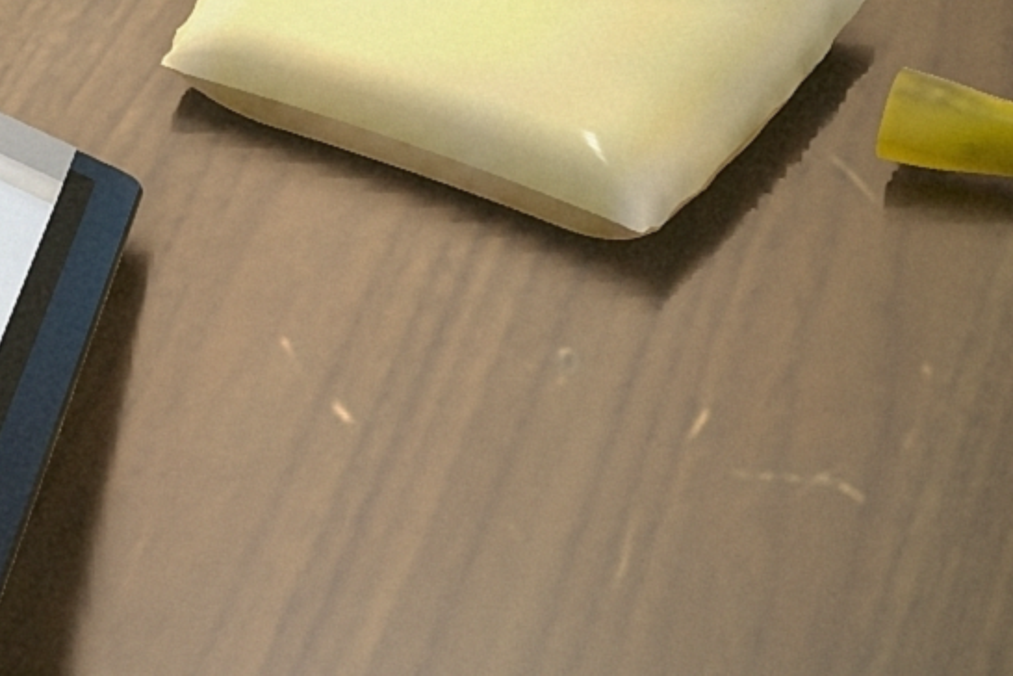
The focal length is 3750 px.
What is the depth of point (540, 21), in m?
0.611
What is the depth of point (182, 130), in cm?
62.9
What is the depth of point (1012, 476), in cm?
54.2
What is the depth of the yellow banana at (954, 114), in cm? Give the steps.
Physical size ~ 1.3 cm
Edges: (943, 168), (961, 85)
Size in the image = sqrt((961 - 943)**2 + (168 - 85)**2) = 85 px
Depth = focal length * physical size / size in the image = 3750 * 1.3 / 85 = 57.4 cm
